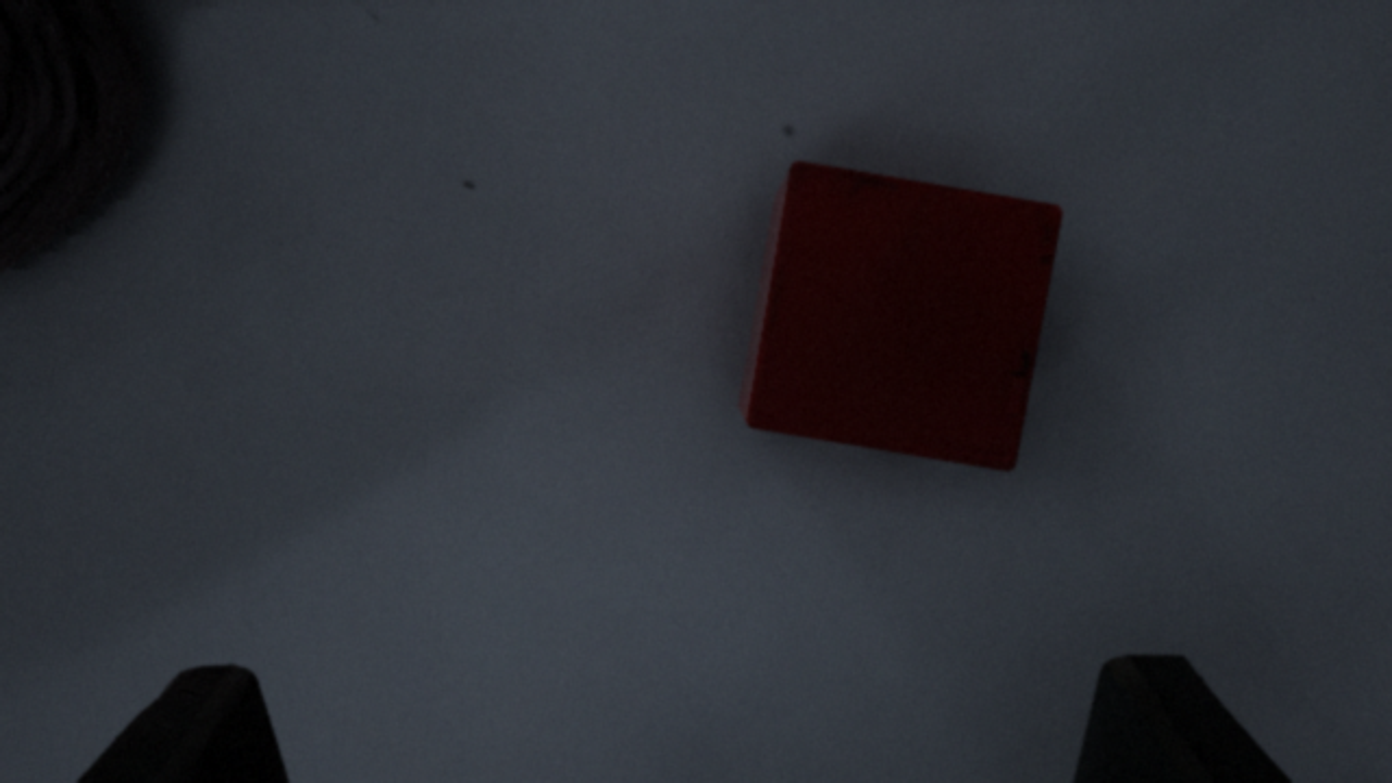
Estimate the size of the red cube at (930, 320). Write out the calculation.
True size ≈ 5.2 cm
Edges: (757, 291), (1039, 339)
Size in pixels = sqrt((1039 - 757)^2 + (339 - 291)^2) = 286 px
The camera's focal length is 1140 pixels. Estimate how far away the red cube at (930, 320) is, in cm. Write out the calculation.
Distance from the camera = focal length * true size / size in pixels = 1140 * 5.2 / 286 = 20.7 cm
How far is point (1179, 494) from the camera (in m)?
0.26
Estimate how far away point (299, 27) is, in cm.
25.2
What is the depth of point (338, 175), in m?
0.25
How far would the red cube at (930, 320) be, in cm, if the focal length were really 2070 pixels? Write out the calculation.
Distance from the camera = focal length * true size / size in pixels = 2070 * 5.2 / 286 = 37.6 cm
